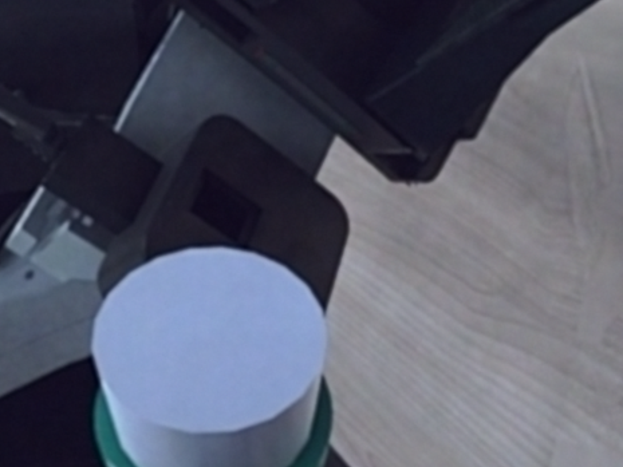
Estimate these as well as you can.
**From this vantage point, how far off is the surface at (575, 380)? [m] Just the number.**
0.242

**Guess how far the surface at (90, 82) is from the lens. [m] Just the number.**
0.188

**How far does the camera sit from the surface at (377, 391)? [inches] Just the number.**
14.1

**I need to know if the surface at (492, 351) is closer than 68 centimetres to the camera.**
yes

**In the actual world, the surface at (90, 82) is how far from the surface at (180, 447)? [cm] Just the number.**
16.7

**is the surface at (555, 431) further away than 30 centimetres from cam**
no

